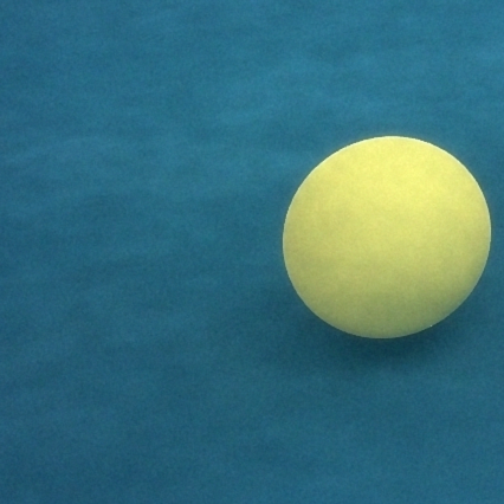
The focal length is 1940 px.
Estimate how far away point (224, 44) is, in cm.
61.5
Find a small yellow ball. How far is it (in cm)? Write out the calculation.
Position in the image: (375, 227)
Edges: (312, 311), (460, 163)
Apparent size = √((460 − 312)² + (311 − 163)²) = 209 px
Physical size ≈ 5.0 cm
Distance = focal length × physical size ÷ apparent size = 1940 × 5.0 ÷ 209 = 46.4 cm
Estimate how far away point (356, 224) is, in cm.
44.4
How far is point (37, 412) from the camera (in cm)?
45.4
